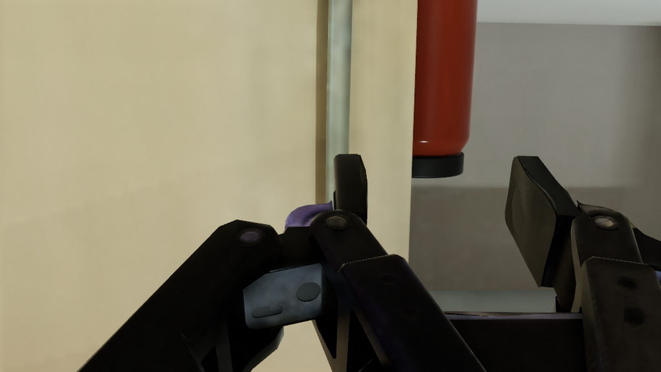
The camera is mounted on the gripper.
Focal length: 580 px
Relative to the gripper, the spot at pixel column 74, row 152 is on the left.
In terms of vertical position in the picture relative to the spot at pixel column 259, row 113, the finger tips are further down.
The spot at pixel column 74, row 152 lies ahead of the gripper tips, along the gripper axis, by 14.3 cm.
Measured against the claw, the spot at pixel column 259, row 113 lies left.
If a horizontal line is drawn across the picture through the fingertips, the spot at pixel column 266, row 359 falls below it.
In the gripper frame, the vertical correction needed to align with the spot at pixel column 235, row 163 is 6.0 cm down.
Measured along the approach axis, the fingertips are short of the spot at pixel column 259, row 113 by 15.5 cm.
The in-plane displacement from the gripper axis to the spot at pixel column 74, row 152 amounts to 17.4 cm left and 5.2 cm down.
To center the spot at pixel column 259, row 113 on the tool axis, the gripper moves 7.1 cm left and 3.2 cm down.
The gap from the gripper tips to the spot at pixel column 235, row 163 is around 18.0 cm.
